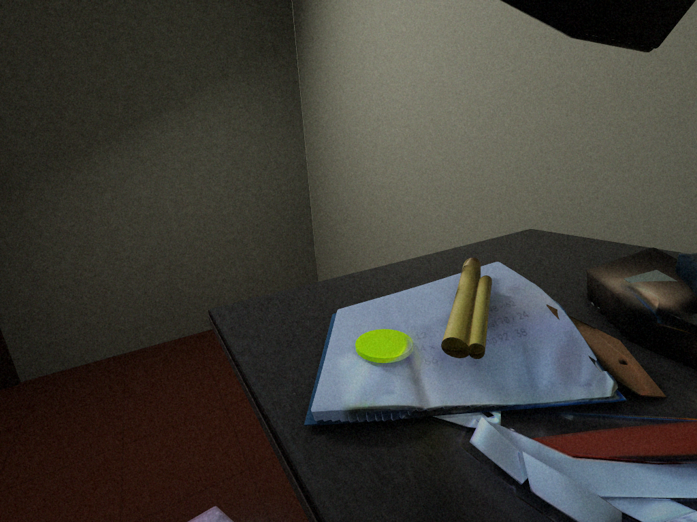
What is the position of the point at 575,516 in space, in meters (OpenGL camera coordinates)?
(0.156, -0.176, -0.249)

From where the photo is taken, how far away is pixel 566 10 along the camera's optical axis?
16.3 centimetres

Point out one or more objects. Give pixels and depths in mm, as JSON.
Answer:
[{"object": "white folded strips", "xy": [595, 493], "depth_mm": 276}, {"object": "neon yellow round lid", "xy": [399, 347], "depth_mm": 425}, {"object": "tan cardboard sheet", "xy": [634, 375], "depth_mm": 396}, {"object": "pale grey scrap", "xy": [655, 274], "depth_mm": 579}]

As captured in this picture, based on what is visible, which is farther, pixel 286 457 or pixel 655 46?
pixel 286 457

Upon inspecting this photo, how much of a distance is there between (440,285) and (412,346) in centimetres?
18.8

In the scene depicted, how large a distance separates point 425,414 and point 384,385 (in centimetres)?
5.0

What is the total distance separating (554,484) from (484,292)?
0.781 ft

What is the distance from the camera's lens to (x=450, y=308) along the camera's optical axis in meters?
0.52

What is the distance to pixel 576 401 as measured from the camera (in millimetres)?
367

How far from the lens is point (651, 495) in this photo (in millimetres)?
273

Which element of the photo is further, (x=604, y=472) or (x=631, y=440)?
(x=631, y=440)

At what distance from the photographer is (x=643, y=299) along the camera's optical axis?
0.48m

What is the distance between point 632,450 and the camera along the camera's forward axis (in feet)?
1.02

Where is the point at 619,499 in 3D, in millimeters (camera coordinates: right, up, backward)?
(204, -180, -273)

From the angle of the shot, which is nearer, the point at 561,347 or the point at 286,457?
the point at 286,457

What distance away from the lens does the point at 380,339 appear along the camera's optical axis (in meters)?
0.45

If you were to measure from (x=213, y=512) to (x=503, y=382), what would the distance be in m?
1.06

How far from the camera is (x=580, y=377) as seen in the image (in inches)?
15.20
